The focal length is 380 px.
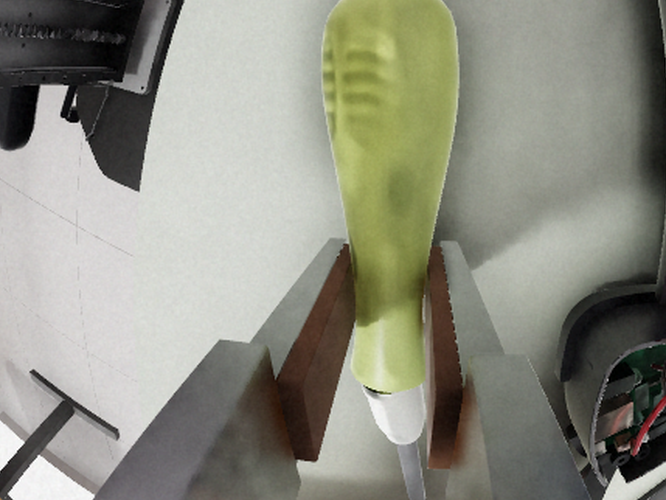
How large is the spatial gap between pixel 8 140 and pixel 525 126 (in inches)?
31.94

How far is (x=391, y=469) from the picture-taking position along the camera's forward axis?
12.7cm

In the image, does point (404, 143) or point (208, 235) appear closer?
point (404, 143)

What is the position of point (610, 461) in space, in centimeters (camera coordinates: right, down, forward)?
(9.1, 7.5, 8.8)

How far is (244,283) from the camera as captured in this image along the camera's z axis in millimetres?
107

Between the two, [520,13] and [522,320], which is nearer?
[520,13]

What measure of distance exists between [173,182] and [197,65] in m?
0.033

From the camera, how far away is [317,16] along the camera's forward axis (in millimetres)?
77

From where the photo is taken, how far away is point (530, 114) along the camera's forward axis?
74 millimetres

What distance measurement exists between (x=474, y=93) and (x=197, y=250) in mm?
85

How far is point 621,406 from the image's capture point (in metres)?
0.077

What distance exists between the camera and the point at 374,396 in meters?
0.079

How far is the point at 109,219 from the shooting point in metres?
1.062

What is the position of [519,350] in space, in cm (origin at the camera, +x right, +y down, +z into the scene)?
(5.3, 3.0, 9.7)

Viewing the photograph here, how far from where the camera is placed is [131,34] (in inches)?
18.85

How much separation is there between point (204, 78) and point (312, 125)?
0.108 feet

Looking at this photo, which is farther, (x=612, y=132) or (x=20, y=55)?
(x=20, y=55)
